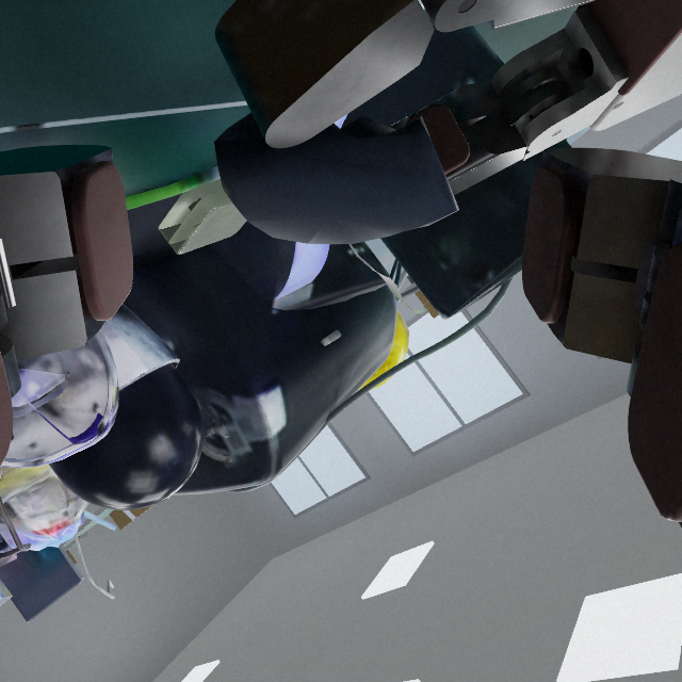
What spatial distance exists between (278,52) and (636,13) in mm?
158

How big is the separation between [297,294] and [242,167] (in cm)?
33.0

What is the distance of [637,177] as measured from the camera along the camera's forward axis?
104mm

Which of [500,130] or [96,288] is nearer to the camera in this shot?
[96,288]

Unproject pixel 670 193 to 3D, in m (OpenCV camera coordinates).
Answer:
(0.049, -0.022, 0.093)

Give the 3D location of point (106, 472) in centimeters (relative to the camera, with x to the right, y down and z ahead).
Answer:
(-14.1, 7.9, 37.2)

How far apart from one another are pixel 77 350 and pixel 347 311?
0.906ft

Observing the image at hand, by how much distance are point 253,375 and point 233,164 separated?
0.270m

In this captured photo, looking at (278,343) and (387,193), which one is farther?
(278,343)

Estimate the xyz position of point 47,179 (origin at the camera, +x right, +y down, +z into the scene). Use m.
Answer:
(-0.050, -0.028, 0.106)

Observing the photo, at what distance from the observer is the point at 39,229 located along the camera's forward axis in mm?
108

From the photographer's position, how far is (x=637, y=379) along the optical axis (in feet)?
0.267

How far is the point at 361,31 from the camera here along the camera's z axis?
144 mm

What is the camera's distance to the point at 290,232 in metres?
0.224

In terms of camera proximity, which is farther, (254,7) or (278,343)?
(278,343)

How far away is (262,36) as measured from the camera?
15.8 cm

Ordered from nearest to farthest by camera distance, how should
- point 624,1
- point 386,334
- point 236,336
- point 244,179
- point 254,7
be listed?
point 254,7
point 244,179
point 624,1
point 236,336
point 386,334

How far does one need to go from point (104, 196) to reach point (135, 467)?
0.930ft

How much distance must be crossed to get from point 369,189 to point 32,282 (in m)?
0.107

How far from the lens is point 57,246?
4.36 inches

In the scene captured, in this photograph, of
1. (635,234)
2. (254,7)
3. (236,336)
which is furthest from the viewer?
(236,336)

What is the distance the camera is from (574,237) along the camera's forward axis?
0.114 metres

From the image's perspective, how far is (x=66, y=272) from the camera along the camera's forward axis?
0.371 feet
